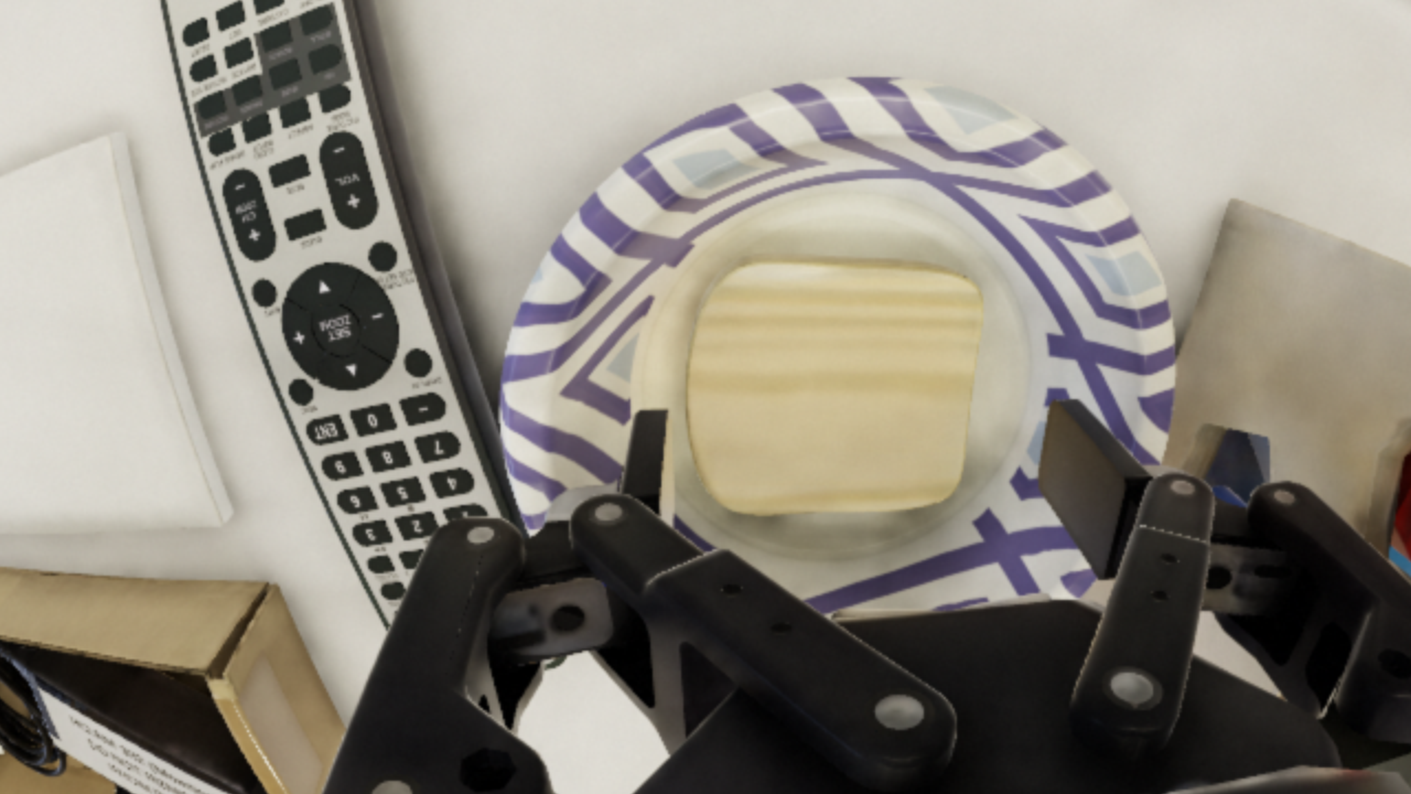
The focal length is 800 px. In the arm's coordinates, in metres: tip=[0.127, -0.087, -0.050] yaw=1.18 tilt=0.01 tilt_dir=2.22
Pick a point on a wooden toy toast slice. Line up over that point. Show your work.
Wooden toy toast slice: at (796, 362)
Going straight down, the gripper lands at: (843, 391)
Error right in the picture ≈ -0.012 m
Error up in the picture ≈ 0.007 m
Picture right, in the arm's axes = (cos(yaw), sin(yaw)) = (cos(1.18), sin(1.18)) = (0.381, 0.925)
Picture up, in the arm's axes = (-sin(yaw), cos(yaw)) = (-0.925, 0.381)
Move = error right · picture right + error up · picture up = -0.012 · (0.381, 0.925) + 0.007 · (-0.925, 0.381) = (-0.011, -0.008) m
New position = tip + move = (0.127, -0.087) + (-0.011, -0.008) = (0.116, -0.095) m
Distance to move = √((-0.011)² + (-0.008)²) = 0.014 m
Already lined up (within 0.02 m)? 0.014 < 0.02, so yes
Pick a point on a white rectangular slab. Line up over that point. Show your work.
White rectangular slab: at (27, 345)
Going straight down, the gripper lands at: (843, 391)
Error right in the picture ≈ -0.240 m
Error up in the picture ≈ 0.016 m
Picture right, in the arm's axes = (cos(yaw), sin(yaw)) = (cos(1.18), sin(1.18)) = (0.381, 0.925)
Picture up, in the arm's axes = (-sin(yaw), cos(yaw)) = (-0.925, 0.381)
Move = error right · picture right + error up · picture up = -0.240 · (0.381, 0.925) + 0.016 · (-0.925, 0.381) = (-0.106, -0.216) m
New position = tip + move = (0.127, -0.087) + (-0.106, -0.216) = (0.021, -0.303) m
Distance to move = √((-0.106)² + (-0.216)²) = 0.241 m
Already lined up (within 0.02 m)? 0.241 ≥ 0.02, so no
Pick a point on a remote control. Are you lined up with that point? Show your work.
Remote control: at (307, 177)
Going straight down, the gripper lands at: (843, 391)
Error right in the picture ≈ -0.118 m
Error up in the picture ≈ 0.056 m
Picture right, in the arm's axes = (cos(yaw), sin(yaw)) = (cos(1.18), sin(1.18)) = (0.381, 0.925)
Picture up, in the arm's axes = (-sin(yaw), cos(yaw)) = (-0.925, 0.381)
Move = error right · picture right + error up · picture up = -0.118 · (0.381, 0.925) + 0.056 · (-0.925, 0.381) = (-0.097, -0.088) m
New position = tip + move = (0.127, -0.087) + (-0.097, -0.088) = (0.030, -0.175) m
Distance to move = √((-0.097)² + (-0.088)²) = 0.131 m
Lined up (within 0.02 m)? 0.131 ≥ 0.02, so no
